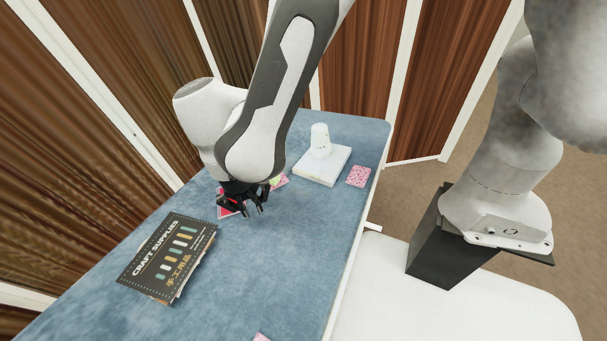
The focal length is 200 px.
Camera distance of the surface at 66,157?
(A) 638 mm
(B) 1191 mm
A
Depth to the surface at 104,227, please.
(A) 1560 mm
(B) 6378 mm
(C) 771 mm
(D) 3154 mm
C
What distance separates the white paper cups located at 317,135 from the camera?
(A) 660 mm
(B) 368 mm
A
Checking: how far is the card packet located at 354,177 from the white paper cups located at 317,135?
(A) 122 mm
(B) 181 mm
B
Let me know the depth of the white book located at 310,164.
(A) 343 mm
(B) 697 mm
B
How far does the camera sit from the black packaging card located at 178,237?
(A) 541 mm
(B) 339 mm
A
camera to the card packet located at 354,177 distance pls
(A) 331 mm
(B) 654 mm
B
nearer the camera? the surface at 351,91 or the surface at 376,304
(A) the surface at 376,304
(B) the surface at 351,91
A
